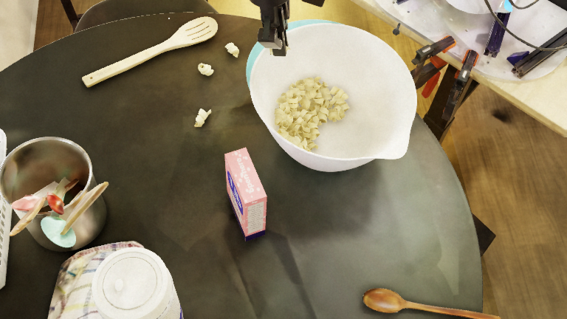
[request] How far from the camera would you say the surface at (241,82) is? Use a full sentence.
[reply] From the lens, the surface at (241,82) is about 51 inches away.
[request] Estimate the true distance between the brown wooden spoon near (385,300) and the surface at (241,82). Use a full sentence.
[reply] From the brown wooden spoon near (385,300) to the surface at (241,82) it is 20 inches.
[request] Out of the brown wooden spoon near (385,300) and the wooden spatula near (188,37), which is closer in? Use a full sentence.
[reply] When the brown wooden spoon near (385,300) and the wooden spatula near (188,37) are compared by distance to the camera, the closer is the brown wooden spoon.
